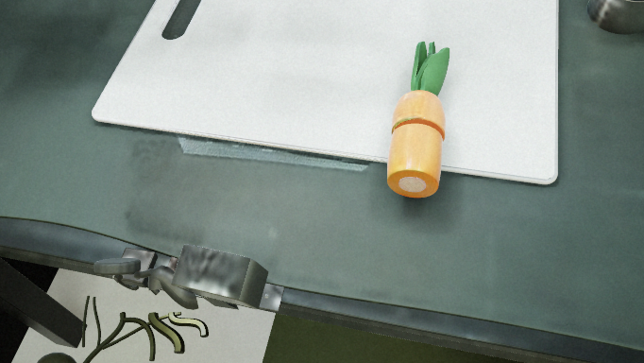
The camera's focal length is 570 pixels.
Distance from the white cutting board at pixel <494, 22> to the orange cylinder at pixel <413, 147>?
0.180 m
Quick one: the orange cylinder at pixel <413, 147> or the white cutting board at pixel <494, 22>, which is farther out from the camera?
the white cutting board
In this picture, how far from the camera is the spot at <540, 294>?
0.357 m
